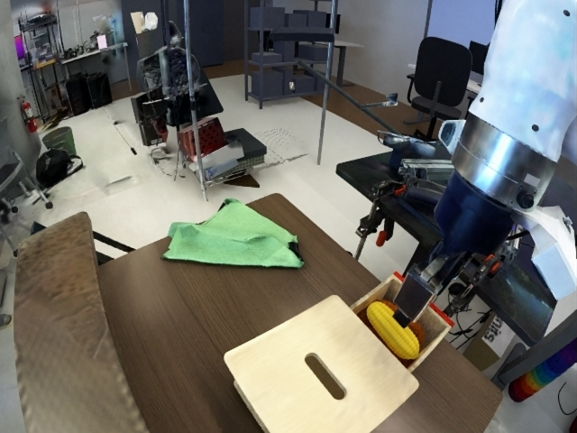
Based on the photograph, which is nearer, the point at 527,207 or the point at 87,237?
the point at 527,207

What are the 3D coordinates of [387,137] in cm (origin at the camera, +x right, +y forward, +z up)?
(24.1, 63.7, 19.3)

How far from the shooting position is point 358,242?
152.7cm

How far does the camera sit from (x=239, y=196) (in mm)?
1800

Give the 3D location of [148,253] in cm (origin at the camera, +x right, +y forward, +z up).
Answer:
(-27.0, 49.1, -7.0)

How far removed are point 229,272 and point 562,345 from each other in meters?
1.11

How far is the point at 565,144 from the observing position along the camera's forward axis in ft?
0.52

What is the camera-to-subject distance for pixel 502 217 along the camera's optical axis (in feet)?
0.56

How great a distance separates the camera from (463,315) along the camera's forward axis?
1.15 m

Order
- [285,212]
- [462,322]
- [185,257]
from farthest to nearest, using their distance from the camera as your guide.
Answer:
[462,322] → [285,212] → [185,257]

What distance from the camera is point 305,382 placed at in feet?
0.78

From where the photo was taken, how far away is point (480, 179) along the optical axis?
169 millimetres

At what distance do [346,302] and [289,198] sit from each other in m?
1.40

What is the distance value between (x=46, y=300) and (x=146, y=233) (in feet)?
4.45

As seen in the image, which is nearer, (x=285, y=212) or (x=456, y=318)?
(x=285, y=212)

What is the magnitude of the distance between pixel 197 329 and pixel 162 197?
1583mm

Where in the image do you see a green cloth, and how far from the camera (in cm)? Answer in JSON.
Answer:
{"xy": [223, 242], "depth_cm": 50.5}

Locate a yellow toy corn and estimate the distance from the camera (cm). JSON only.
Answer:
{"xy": [379, 311], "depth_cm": 32.4}

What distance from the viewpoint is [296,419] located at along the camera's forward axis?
20.9 centimetres
